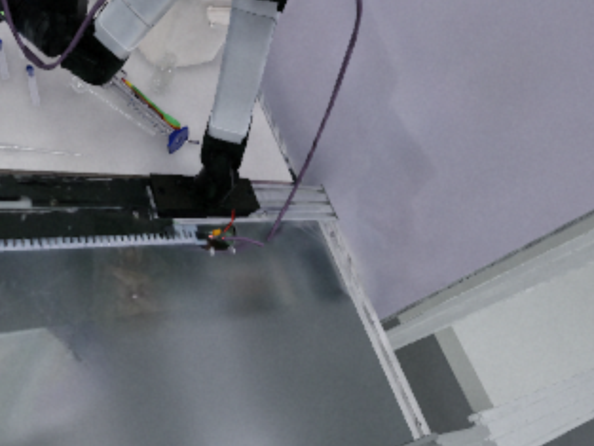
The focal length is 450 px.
What is the depth value of the clear measuring cylinder located at (175, 139)?
Answer: 78.0 cm
Need depth of pixel (278, 334) from the camera.
Answer: 70.9 cm
If you measured from the camera, would pixel (346, 295) or pixel (44, 431) be closer?
Answer: pixel (44, 431)
Compare pixel (283, 283) with pixel (319, 437): which one is closer to the camera?
Answer: pixel (319, 437)
Can you estimate how far pixel (346, 295) is from the clear measuring cylinder located at (175, 139)?
Answer: 42.1 cm
